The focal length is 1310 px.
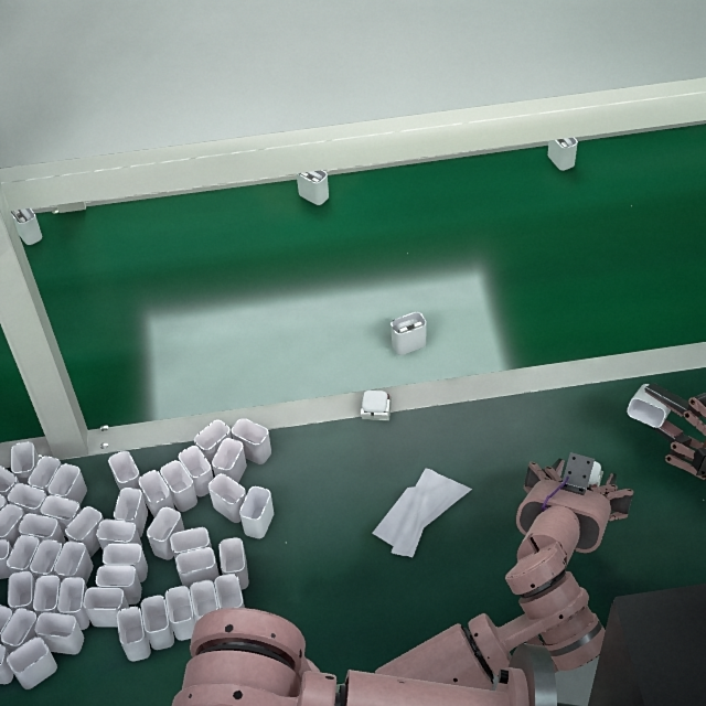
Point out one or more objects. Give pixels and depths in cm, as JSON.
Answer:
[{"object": "white cloth", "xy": [396, 526], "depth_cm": 155.0}, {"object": "empty shell", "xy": [234, 563], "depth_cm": 153.0}, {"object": "grey post", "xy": [43, 348], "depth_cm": 146.5}]

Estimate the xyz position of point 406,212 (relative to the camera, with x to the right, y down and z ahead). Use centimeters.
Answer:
(7.7, -20.2, 188.0)

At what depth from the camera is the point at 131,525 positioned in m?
1.52

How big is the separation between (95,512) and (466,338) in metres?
0.54

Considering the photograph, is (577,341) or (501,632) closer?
(501,632)

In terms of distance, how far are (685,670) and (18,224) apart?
4.112 feet

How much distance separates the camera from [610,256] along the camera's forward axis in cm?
180.9

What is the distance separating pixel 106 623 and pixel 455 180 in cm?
82.8

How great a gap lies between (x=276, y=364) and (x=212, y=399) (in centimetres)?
9.8

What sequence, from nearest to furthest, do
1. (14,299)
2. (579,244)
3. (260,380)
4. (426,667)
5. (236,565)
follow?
1. (426,667)
2. (14,299)
3. (236,565)
4. (260,380)
5. (579,244)

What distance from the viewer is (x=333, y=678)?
934 millimetres

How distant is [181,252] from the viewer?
1.85 metres

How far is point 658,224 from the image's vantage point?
6.043 feet

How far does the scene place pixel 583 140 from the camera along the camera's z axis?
195.3 cm

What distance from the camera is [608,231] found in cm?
183.9

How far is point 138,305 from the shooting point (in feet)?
5.89

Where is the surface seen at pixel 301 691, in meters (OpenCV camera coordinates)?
(-0.036, 0.238, 0.919)

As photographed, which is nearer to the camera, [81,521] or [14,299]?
[14,299]
